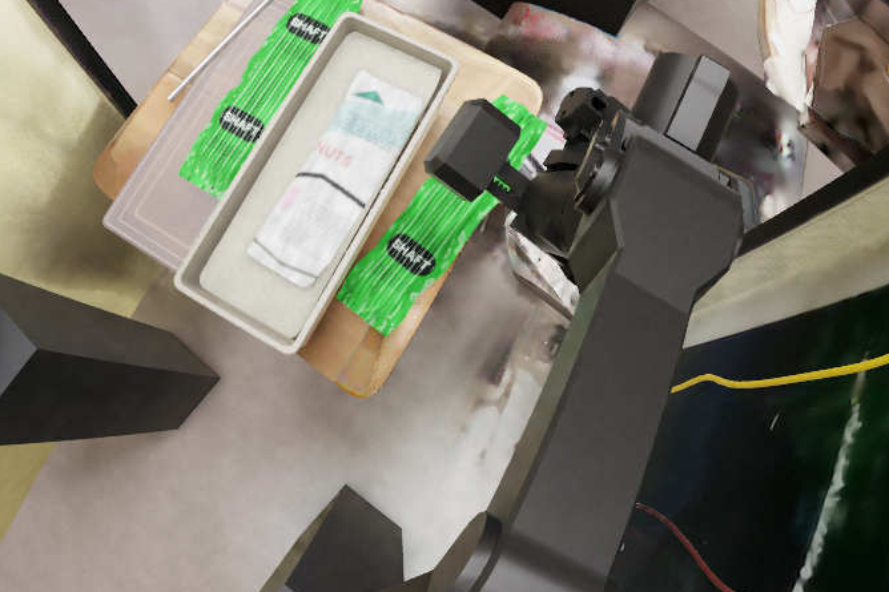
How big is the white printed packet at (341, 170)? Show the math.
Physical span ≈ 18.1 cm
Opposite edges: (277, 272), (395, 87)
Span in the image = √((395 - 277)² + (272 - 87)²) = 219 px
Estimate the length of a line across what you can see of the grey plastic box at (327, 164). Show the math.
Physical span ≈ 28.0 cm
Opposite edges: (232, 323), (405, 34)
Span in the image = √((405 - 232)² + (323 - 34)²) = 337 px
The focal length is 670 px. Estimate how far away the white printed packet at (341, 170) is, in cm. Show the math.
Depth = focal length · physical span / span in the image = 670 · 18.1 / 219 = 55.4 cm
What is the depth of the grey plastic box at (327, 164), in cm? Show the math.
Depth = focal length · physical span / span in the image = 670 · 28.0 / 337 = 55.7 cm
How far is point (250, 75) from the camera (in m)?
0.617
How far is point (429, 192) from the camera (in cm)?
59.5
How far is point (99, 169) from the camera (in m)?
0.633
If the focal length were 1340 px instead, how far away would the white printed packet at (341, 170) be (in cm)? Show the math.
Depth = focal length · physical span / span in the image = 1340 · 18.1 / 219 = 110.7 cm
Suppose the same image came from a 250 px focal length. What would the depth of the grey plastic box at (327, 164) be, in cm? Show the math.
Depth = focal length · physical span / span in the image = 250 · 28.0 / 337 = 20.8 cm
